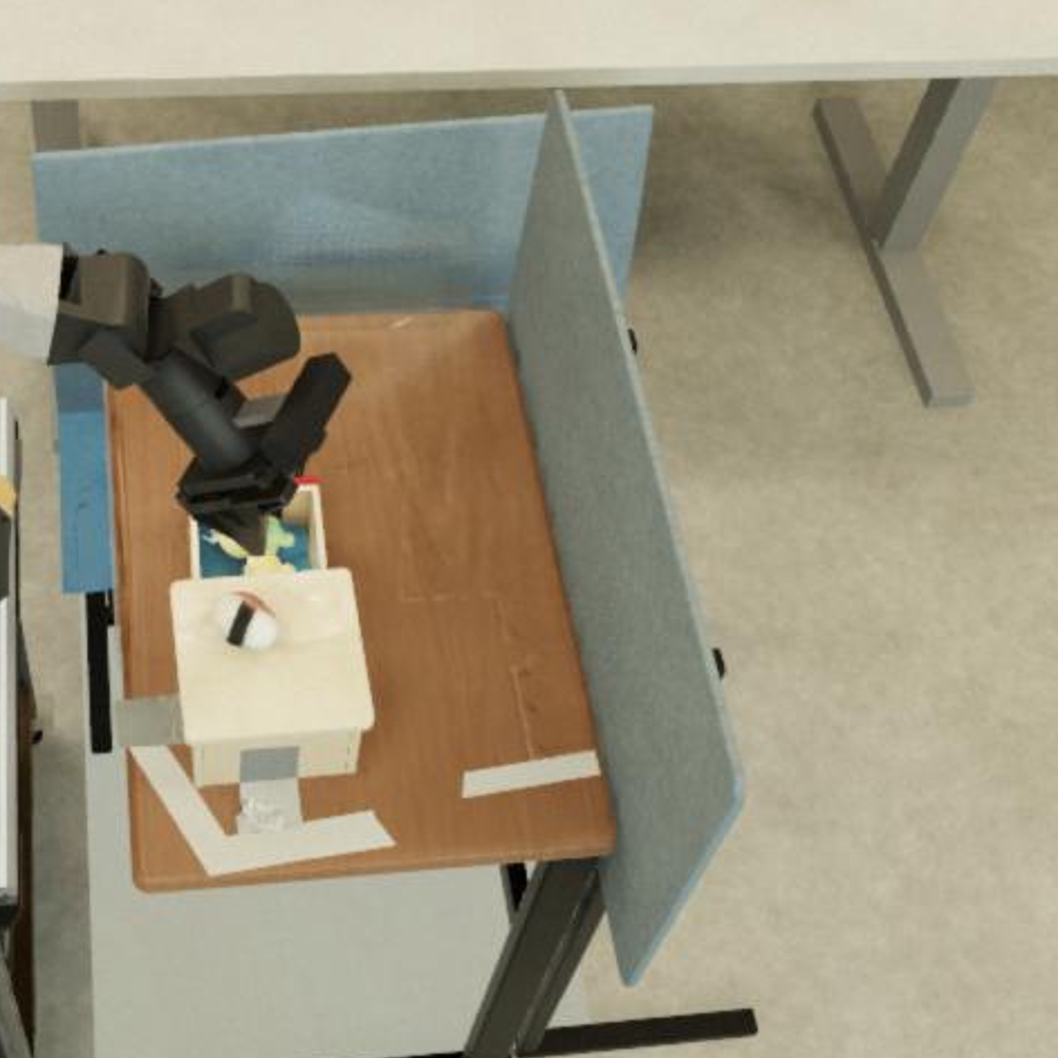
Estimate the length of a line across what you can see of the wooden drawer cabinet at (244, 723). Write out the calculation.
Physical size ≈ 21.1 cm
Endpoints: (233, 576), (253, 833)
Apparent size = sqrt((253 - 233)^2 + (833 - 576)^2) = 258 px
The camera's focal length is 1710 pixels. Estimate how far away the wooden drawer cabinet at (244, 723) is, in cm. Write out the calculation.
Depth = focal length * physical size / apparent size = 1710 * 21.1 / 258 = 139.8 cm
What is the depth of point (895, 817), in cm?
218.7
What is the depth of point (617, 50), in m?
1.89
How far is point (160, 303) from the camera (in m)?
1.21
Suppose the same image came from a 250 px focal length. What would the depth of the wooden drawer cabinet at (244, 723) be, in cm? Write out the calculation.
Depth = focal length * physical size / apparent size = 250 * 21.1 / 258 = 20.4 cm
